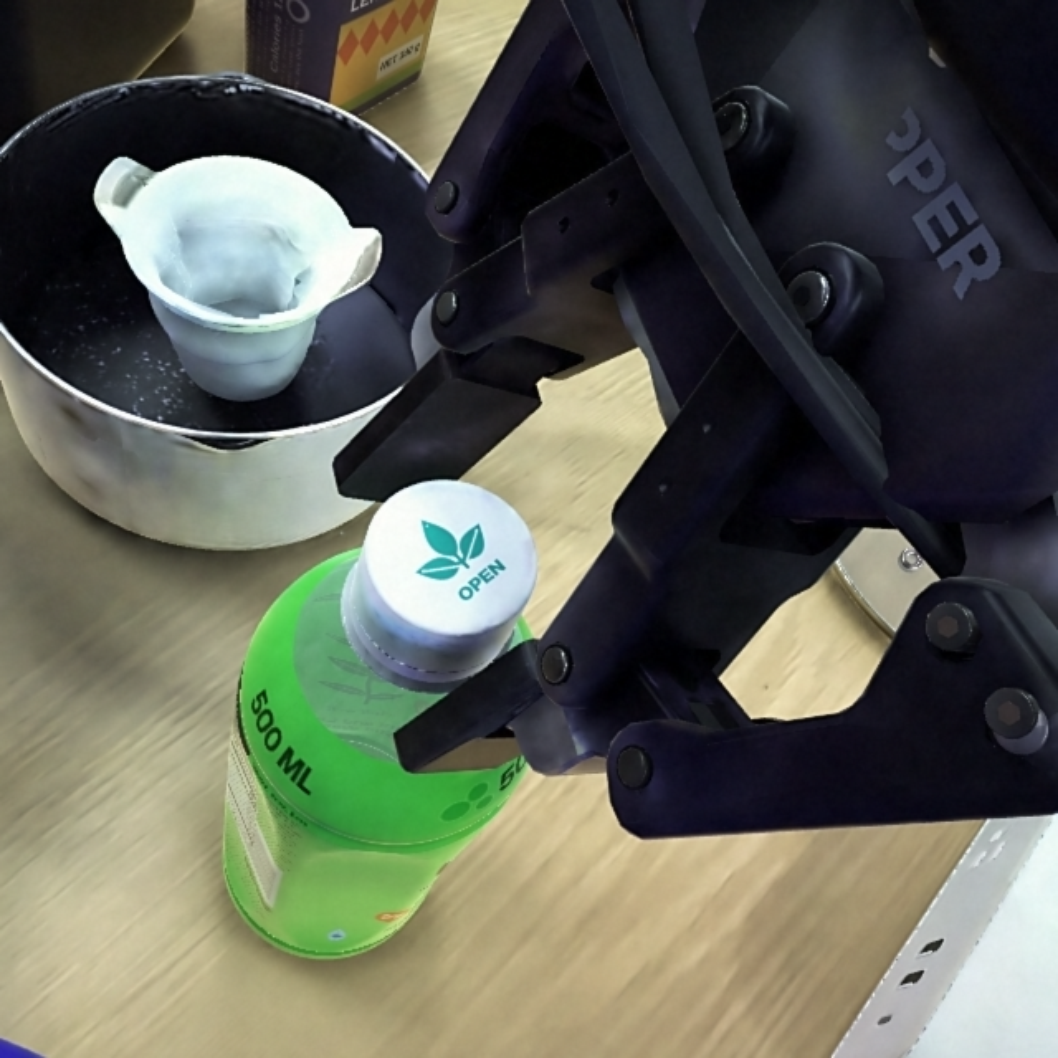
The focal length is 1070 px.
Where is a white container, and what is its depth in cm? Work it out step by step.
Position in the image: (260, 301)
Edges: (160, 323), (281, 167)
Size in the image = √((281 - 160)² + (323 - 167)²) = 197 px
Actual size ≈ 7.2 cm
Distance from the camera = focal length × actual size / size in the image = 1070 × 7.2 / 197 = 39.1 cm
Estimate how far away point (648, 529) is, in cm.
12.9
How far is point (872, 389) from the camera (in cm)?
11.6
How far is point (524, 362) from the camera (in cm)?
17.7
